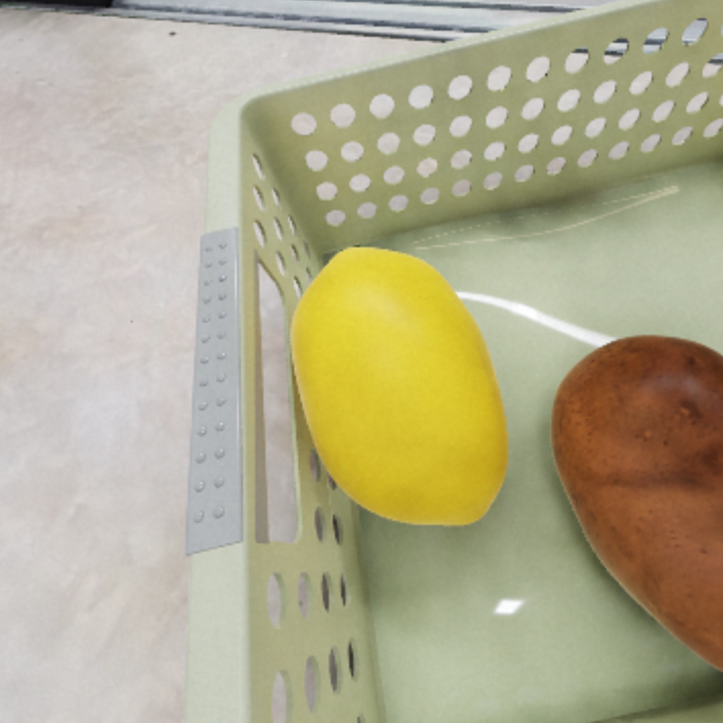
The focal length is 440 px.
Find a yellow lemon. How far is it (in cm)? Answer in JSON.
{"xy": [380, 427], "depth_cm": 10.8}
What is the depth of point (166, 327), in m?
0.213
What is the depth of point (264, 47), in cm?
33.4
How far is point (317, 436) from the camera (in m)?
0.118
